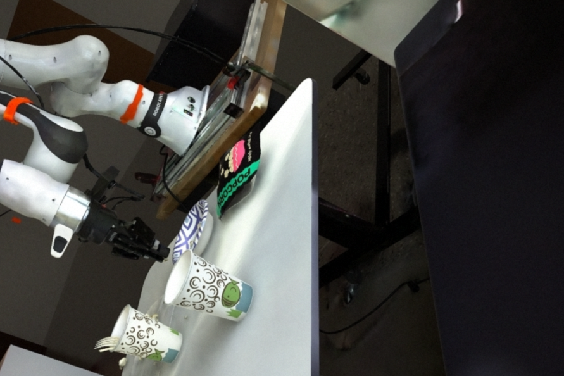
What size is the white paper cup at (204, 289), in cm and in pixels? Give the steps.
Actual size ≈ 13.4 cm
Edge pixels: (170, 273), (247, 311)
Size in pixels = √((247 - 170)² + (311 - 273)²) = 86 px
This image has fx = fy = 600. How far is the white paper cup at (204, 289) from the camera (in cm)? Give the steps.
Distance from the camera = focal length × actual size / size in pixels = 600 × 13.4 / 86 = 93.5 cm
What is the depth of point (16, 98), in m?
1.189
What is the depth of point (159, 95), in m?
1.622
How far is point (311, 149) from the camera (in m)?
0.940
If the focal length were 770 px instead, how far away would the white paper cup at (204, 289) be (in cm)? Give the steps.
Distance from the camera = focal length × actual size / size in pixels = 770 × 13.4 / 86 = 120.0 cm
